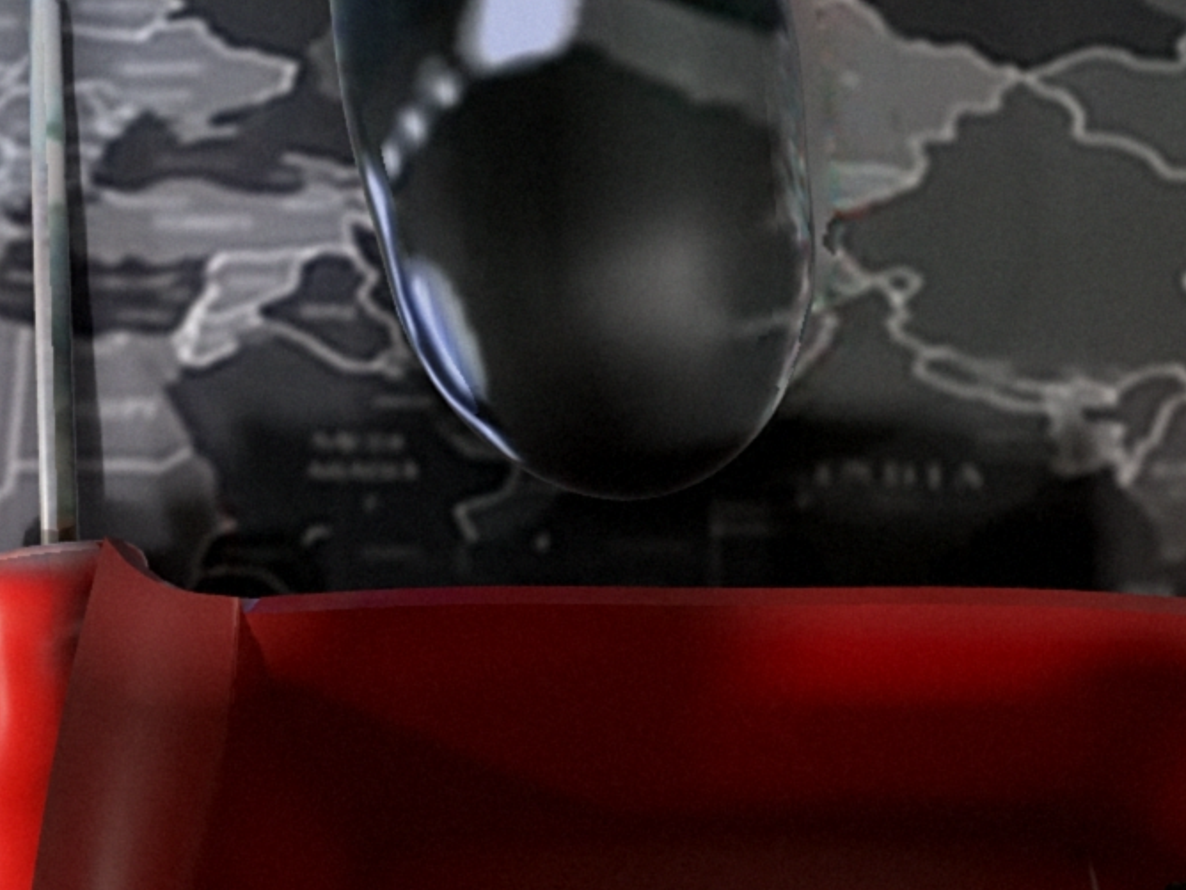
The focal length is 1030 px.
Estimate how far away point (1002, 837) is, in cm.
12.1
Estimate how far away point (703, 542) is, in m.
0.159
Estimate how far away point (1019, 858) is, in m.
0.120
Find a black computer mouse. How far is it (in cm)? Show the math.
Position in the image: (643, 301)
Edge pixels: (355, 157), (804, 82)
Size in the image = sqrt((804 - 355)^2 + (157 - 82)^2) = 455 px
Real size ≈ 6.1 cm
Distance = focal length * real size / size in the image = 1030 * 6.1 / 455 = 13.8 cm
